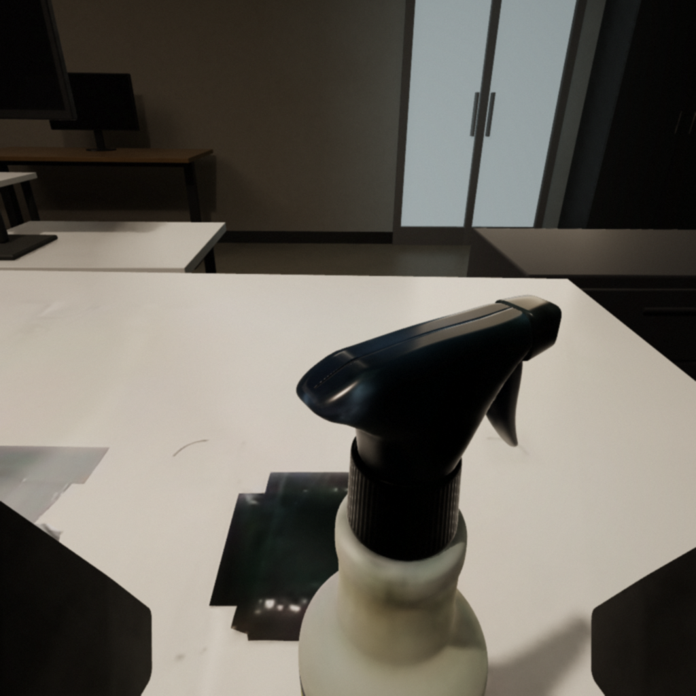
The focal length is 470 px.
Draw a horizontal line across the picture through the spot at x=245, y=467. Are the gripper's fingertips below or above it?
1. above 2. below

2.

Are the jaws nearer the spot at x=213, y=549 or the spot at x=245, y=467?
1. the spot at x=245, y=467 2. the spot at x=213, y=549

2.

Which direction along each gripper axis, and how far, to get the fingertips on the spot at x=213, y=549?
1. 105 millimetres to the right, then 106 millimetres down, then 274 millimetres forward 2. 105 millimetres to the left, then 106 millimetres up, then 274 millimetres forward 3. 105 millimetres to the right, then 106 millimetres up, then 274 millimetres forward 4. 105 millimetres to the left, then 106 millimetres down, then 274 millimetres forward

4.

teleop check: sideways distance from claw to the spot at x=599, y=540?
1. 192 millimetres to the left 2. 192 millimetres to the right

2.

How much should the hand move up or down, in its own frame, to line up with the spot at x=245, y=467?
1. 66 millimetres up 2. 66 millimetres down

2.

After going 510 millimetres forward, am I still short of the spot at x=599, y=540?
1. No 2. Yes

1.

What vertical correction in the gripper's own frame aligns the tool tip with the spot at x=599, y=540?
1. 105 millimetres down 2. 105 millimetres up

1.

